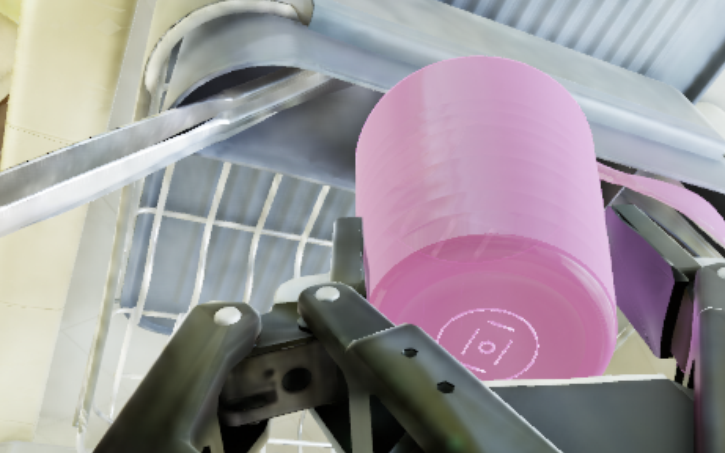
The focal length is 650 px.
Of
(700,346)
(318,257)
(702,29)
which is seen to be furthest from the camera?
(318,257)

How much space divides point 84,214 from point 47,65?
0.370ft

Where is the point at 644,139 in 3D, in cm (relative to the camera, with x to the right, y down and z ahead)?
(13.0, -4.0, 30.1)

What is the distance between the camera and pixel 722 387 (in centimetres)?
8.6

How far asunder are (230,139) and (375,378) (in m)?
0.174

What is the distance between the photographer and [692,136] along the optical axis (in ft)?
1.013

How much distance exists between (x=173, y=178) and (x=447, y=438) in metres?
0.340

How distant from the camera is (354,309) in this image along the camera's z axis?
0.116m

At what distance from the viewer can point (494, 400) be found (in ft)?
0.280

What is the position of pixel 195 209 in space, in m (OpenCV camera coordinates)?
(-0.106, -0.010, 0.410)

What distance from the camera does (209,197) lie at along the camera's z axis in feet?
1.321

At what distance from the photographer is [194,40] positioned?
25.3 centimetres

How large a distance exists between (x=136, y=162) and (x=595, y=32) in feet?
0.873

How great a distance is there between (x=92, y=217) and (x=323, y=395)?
0.377m

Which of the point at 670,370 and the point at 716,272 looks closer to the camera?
the point at 716,272

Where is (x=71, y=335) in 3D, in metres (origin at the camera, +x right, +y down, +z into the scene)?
(-0.239, 0.090, 0.528)

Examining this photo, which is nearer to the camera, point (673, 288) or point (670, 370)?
point (673, 288)

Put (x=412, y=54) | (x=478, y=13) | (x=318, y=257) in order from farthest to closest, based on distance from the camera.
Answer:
(x=318, y=257), (x=478, y=13), (x=412, y=54)

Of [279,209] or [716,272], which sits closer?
[716,272]

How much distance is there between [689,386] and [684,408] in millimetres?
13

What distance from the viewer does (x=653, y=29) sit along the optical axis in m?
0.364

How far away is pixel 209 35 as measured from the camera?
0.245 m

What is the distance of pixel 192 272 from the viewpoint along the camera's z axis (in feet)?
1.463
